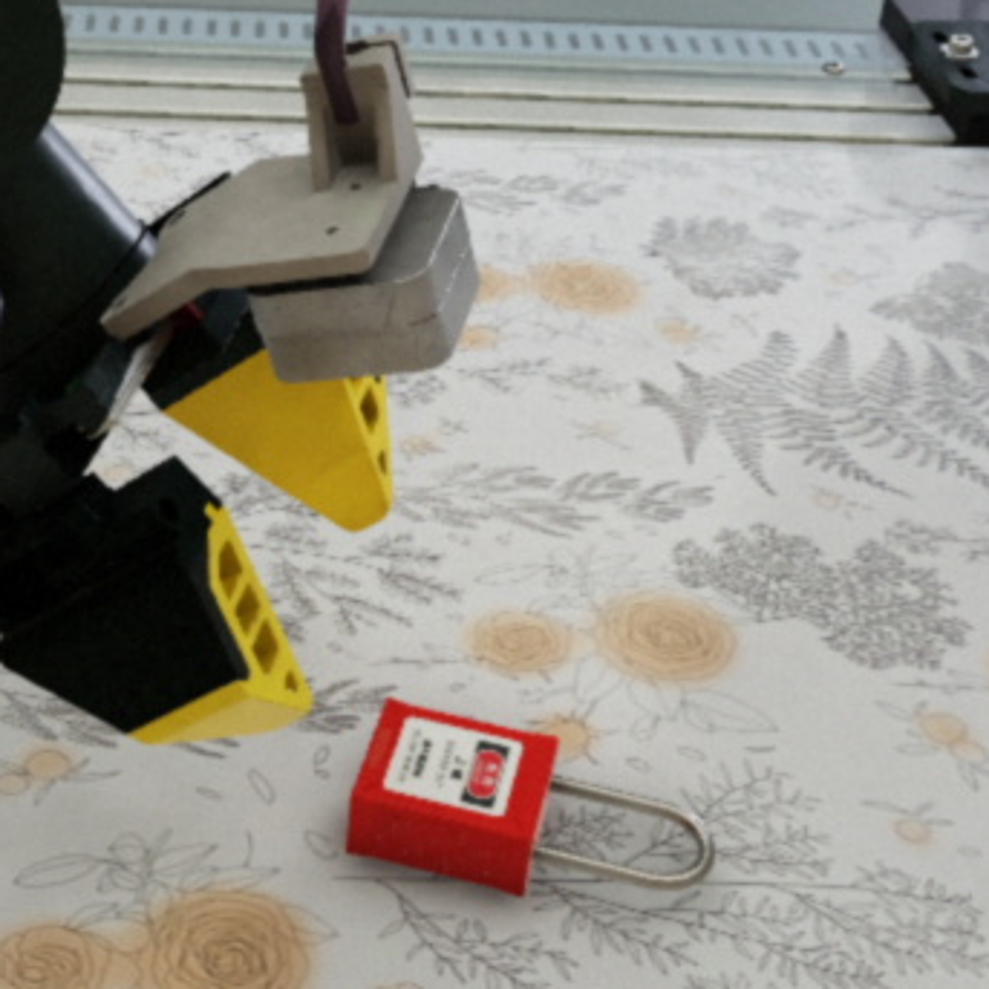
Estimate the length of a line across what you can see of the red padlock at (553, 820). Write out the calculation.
Physical size ≈ 8.8 cm
Endpoints: (360, 772), (714, 860)
Size in the image = √((714 − 360)² + (860 − 772)²) = 365 px
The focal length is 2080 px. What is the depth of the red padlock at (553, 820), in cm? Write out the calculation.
Distance = focal length × physical size ÷ size in the image = 2080 × 8.8 ÷ 365 = 50.1 cm
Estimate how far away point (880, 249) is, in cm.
79.1
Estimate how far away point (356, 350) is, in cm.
44.3
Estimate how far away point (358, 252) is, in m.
0.430
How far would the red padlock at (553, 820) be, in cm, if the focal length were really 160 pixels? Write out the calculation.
Distance = focal length × physical size ÷ size in the image = 160 × 8.8 ÷ 365 = 3.9 cm
